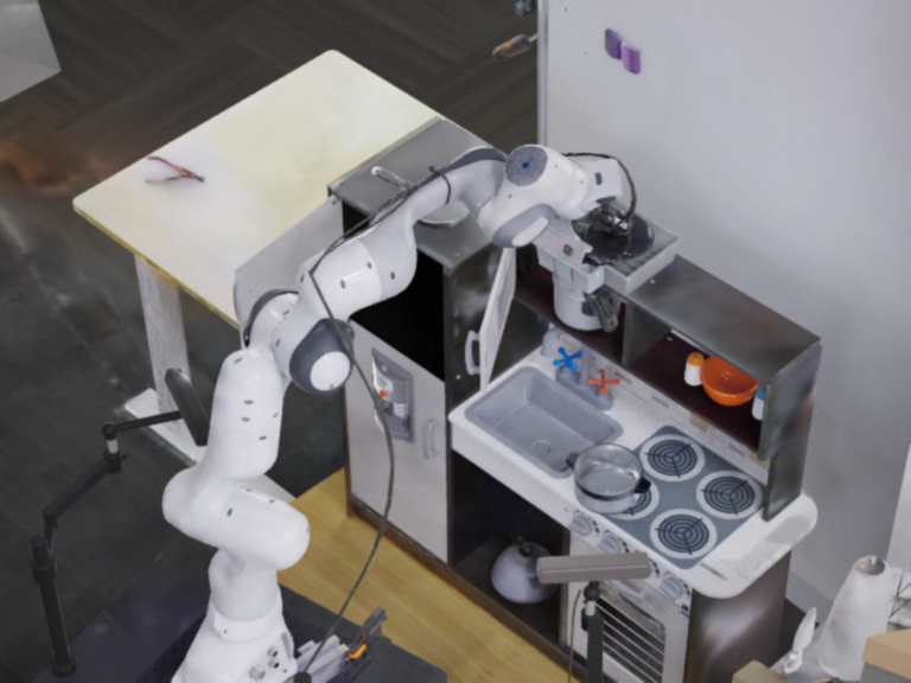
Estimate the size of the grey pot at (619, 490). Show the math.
Physical size ≈ 13.5 cm
Edges: (598, 443), (620, 513)
Size in the image = √((620 - 598)² + (513 - 443)²) = 73 px
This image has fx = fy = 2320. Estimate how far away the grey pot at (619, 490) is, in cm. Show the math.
Distance from the camera = focal length × physical size / size in the image = 2320 × 13.5 / 73 = 429.0 cm
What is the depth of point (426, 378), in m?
4.293
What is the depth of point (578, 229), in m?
4.089
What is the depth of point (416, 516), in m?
4.590
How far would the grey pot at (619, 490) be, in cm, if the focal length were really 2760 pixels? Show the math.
Distance from the camera = focal length × physical size / size in the image = 2760 × 13.5 / 73 = 510.4 cm
